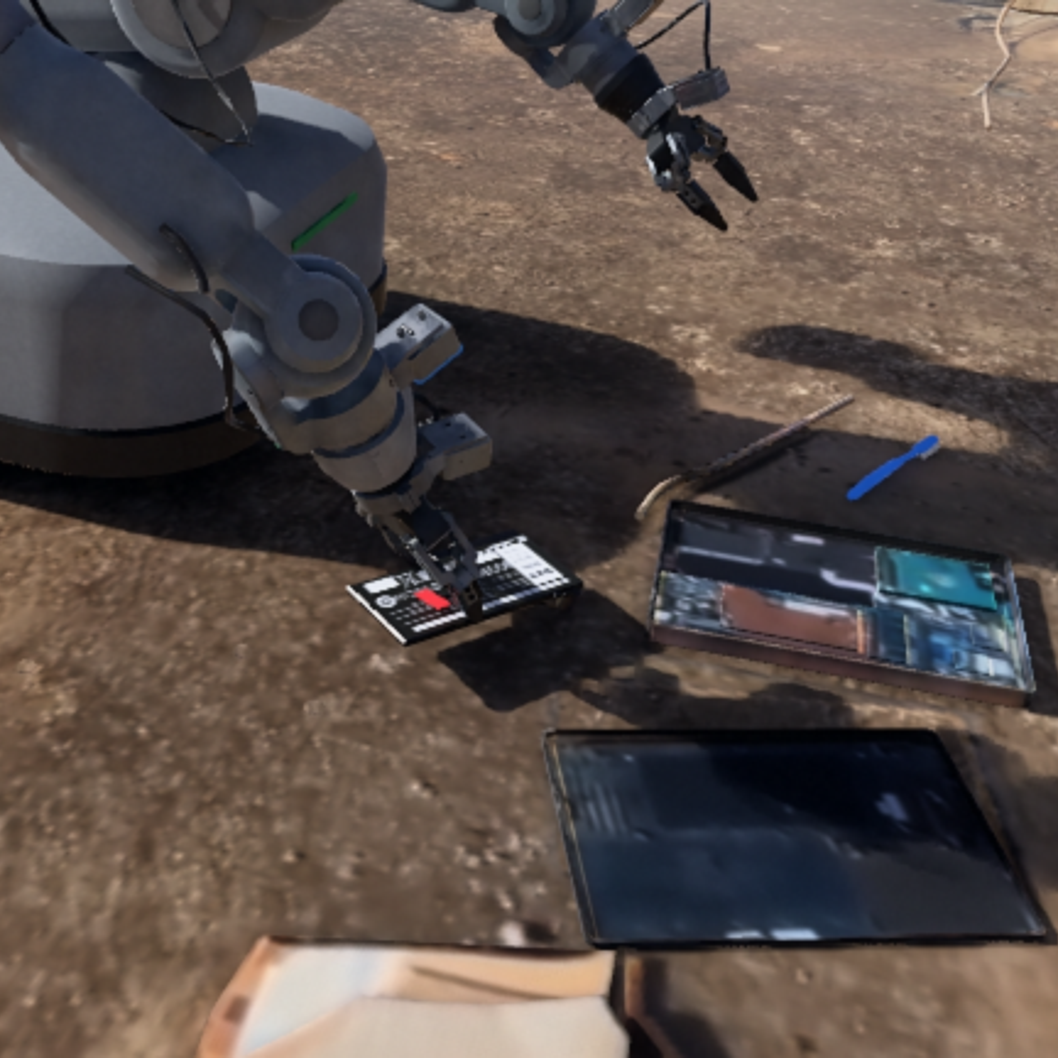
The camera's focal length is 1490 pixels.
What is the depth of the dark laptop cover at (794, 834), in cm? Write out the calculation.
Physical size ≈ 31.4 cm
Edges: (561, 839), (991, 831)
Apparent size = √((991 − 561)² + (839 − 831)²) = 430 px
Distance from the camera = focal length × physical size / apparent size = 1490 × 31.4 / 430 = 108.8 cm
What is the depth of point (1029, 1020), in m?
0.927
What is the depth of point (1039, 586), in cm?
135.6
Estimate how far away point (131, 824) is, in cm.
102.1
